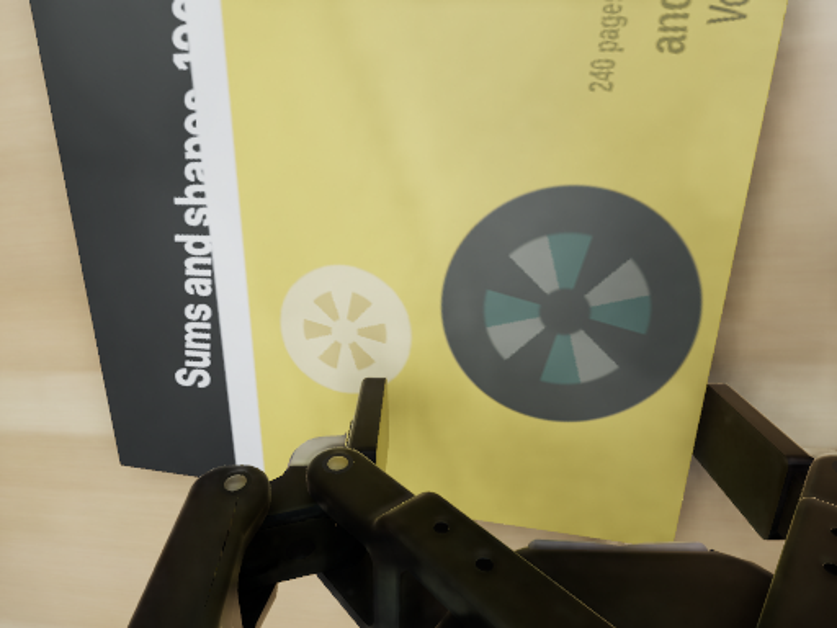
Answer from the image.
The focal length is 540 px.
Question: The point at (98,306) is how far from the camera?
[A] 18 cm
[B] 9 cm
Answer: A

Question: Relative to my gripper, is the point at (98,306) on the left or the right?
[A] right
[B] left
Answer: B

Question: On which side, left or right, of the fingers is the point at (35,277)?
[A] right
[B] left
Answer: B

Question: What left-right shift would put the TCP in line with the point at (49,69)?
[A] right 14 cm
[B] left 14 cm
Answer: B

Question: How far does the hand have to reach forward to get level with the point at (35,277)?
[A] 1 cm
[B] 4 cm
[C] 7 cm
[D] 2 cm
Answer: B

